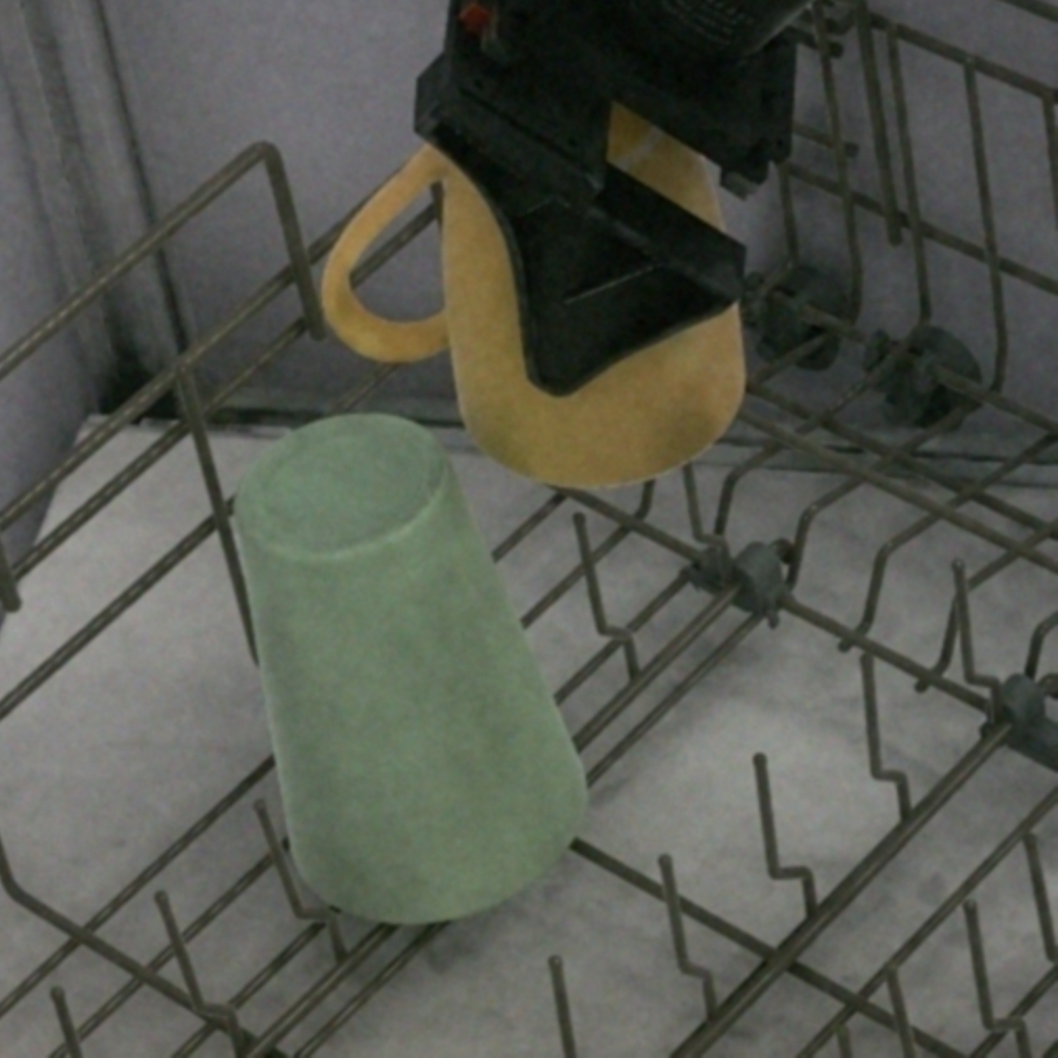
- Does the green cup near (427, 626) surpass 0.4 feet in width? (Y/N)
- N
